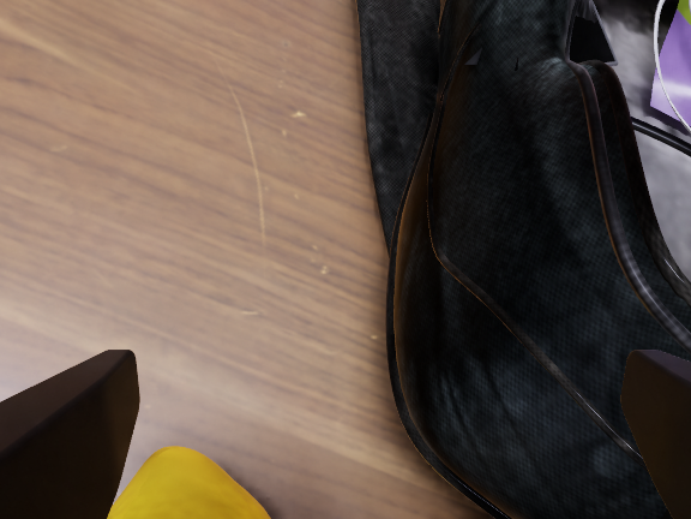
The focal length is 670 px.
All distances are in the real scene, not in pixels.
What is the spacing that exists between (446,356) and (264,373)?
0.076 meters

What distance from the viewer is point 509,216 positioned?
0.671ft

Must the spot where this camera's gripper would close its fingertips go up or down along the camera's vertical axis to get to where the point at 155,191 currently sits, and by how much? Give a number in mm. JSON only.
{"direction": "up", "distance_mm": 47}

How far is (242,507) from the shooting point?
7.54 inches

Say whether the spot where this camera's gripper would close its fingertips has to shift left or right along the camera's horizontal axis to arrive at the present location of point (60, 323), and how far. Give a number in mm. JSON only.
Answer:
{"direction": "left", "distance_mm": 107}

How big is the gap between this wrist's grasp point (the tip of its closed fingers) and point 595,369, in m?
0.093

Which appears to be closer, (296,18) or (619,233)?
(619,233)

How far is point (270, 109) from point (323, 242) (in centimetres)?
6.5

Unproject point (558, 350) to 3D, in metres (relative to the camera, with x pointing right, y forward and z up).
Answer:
(0.058, 0.184, -0.025)

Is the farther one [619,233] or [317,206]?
[317,206]

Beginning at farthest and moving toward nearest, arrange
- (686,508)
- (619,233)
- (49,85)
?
1. (49,85)
2. (619,233)
3. (686,508)

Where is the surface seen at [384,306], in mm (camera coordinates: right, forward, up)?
(16, 276, -20)

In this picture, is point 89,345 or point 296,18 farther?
point 296,18

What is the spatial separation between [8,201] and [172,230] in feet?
0.197

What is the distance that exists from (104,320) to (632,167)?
0.181 meters

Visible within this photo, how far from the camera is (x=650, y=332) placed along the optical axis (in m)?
0.173

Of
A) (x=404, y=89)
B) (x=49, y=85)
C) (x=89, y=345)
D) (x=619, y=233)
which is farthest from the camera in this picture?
(x=404, y=89)

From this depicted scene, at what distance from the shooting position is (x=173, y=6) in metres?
0.298

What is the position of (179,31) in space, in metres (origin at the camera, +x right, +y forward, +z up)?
(-0.074, 0.294, 0.101)

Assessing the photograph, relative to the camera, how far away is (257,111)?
292mm

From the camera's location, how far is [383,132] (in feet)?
0.952

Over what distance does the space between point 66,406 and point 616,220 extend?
0.148 metres

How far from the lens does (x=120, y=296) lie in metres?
0.246

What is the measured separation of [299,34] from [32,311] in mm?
172

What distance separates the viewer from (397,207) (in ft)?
0.915

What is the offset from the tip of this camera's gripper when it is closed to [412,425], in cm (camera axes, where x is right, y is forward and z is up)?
(1.6, 11.1, -3.5)

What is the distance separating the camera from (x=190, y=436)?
23.5 centimetres
